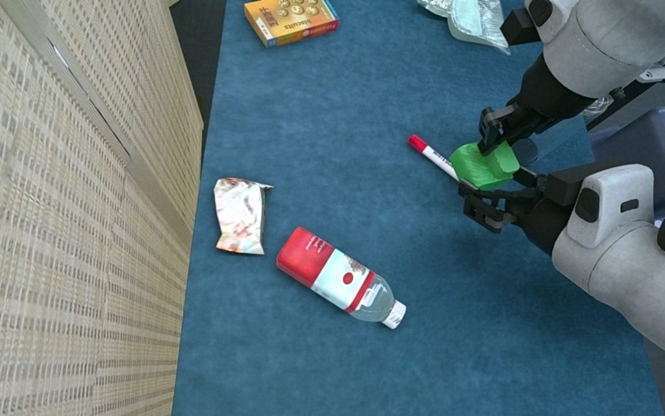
Input: What's the range from the camera to the plastic bottle at [321, 277]?
(A) 11.2 centimetres
(B) 24.0 centimetres
(C) 5.2 centimetres
(D) 51.6 centimetres
Output: D
Input: Judging by depth only, is the spot at pixel [458, 165] nearer to the viewer than the spot at pixel [584, 228]?
(A) No
(B) Yes
Output: A
Input: Checking: how far is the spot at pixel [543, 216] from my camera right now?
(A) 21.2 centimetres
(B) 84.3 centimetres
(C) 42.3 centimetres
Output: C
Input: Is the spot at pixel [580, 227] less than 17 centimetres from the camera?
(A) Yes
(B) No
Output: B
